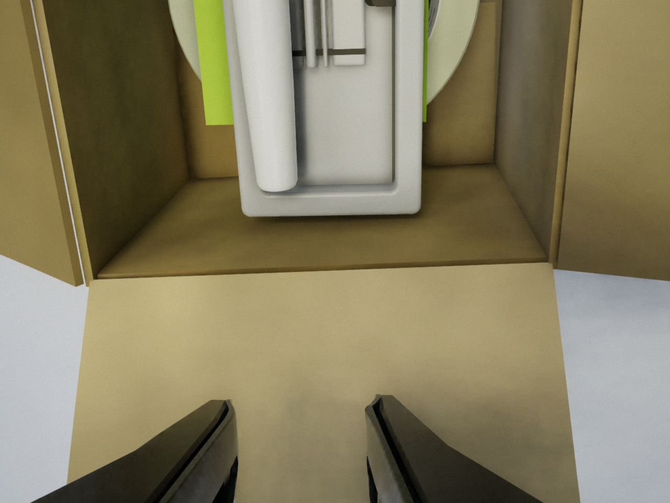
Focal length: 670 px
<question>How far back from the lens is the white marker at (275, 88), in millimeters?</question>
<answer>187 millimeters</answer>
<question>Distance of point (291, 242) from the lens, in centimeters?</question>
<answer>21.0 centimeters</answer>
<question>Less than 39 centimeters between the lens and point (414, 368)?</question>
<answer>yep</answer>
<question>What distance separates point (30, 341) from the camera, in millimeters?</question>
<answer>335 millimeters</answer>
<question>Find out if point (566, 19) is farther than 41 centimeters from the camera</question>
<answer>nope</answer>
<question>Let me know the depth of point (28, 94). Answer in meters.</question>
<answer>0.176 meters</answer>
